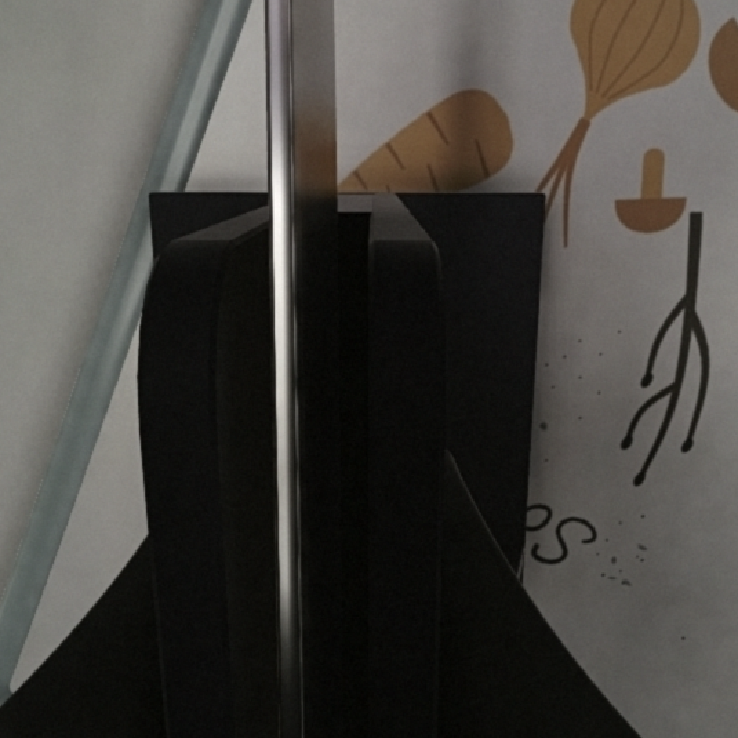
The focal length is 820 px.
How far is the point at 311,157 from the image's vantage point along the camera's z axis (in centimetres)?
6.2

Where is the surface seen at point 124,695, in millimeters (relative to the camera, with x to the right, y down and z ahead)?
(-20, 27, 68)

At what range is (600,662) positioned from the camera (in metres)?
0.216

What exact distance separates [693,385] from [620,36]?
0.265ft

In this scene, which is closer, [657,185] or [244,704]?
[244,704]

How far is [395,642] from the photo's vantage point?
56mm

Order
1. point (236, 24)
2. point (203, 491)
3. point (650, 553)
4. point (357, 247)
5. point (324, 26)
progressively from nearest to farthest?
point (203, 491), point (324, 26), point (357, 247), point (236, 24), point (650, 553)

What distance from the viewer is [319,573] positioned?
6.7 cm

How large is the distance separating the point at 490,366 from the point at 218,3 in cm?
9.6

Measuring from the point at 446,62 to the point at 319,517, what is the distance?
140mm

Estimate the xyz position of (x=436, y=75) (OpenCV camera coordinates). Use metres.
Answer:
(0.015, -0.063, 0.182)

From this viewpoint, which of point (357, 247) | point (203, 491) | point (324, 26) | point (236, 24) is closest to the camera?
point (203, 491)

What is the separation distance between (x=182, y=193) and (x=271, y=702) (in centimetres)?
11.3

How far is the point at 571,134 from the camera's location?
0.605 feet

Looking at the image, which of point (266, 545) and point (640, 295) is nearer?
point (266, 545)

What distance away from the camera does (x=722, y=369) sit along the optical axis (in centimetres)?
19.6

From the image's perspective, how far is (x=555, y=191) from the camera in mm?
187

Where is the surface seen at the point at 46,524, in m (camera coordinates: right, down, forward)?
(-0.082, 0.040, 0.207)

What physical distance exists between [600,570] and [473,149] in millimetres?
110

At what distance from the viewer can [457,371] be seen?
6.83 inches

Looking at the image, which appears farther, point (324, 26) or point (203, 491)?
point (324, 26)

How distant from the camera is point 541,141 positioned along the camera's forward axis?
0.185m

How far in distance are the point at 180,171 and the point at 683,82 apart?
0.367 ft
